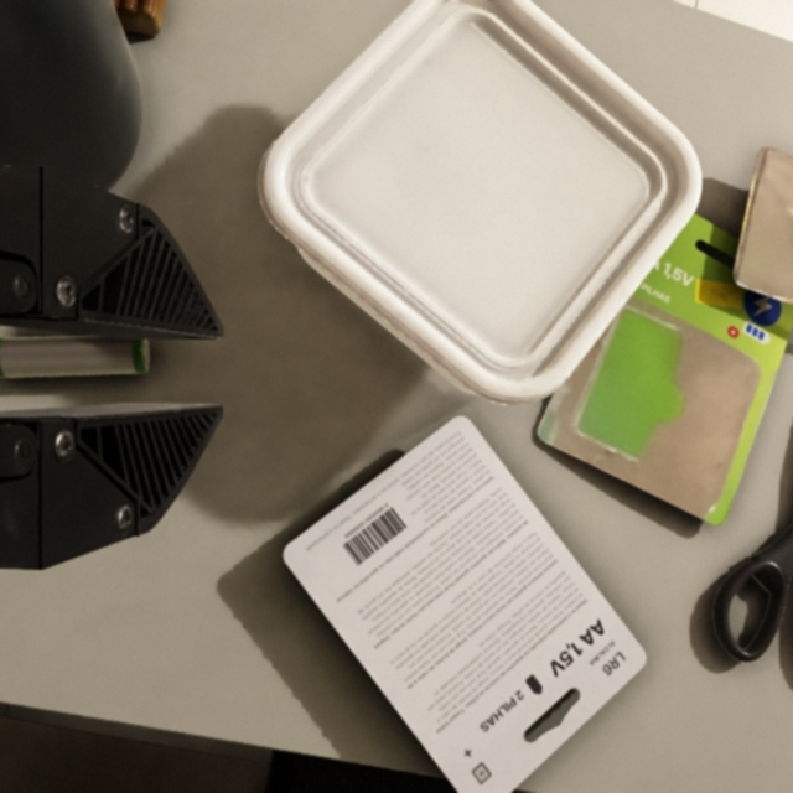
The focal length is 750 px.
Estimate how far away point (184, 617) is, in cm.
26.7
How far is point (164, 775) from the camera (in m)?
1.178
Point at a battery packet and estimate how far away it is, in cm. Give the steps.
Pixel: (439, 527)
Edges: (370, 482), (566, 740)
Size in pixels = √((566 - 370)² + (740 - 482)²) = 324 px
Actual size ≈ 11.6 cm
Depth = focal length × actual size / size in pixels = 750 × 11.6 / 324 = 26.9 cm
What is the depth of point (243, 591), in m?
0.272
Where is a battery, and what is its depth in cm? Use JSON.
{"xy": [107, 350], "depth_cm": 26.2}
